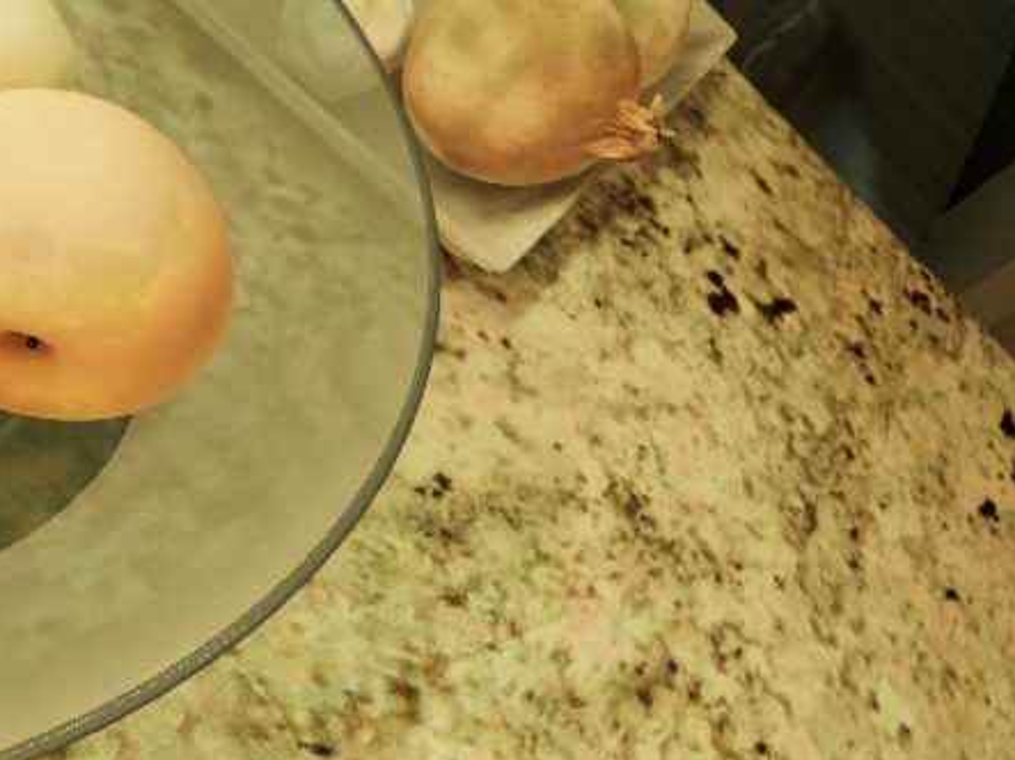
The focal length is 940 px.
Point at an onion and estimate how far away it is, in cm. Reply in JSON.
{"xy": [484, 81], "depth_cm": 34.5}
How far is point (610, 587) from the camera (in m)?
0.379
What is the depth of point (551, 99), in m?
0.351
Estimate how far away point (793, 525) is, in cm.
45.0
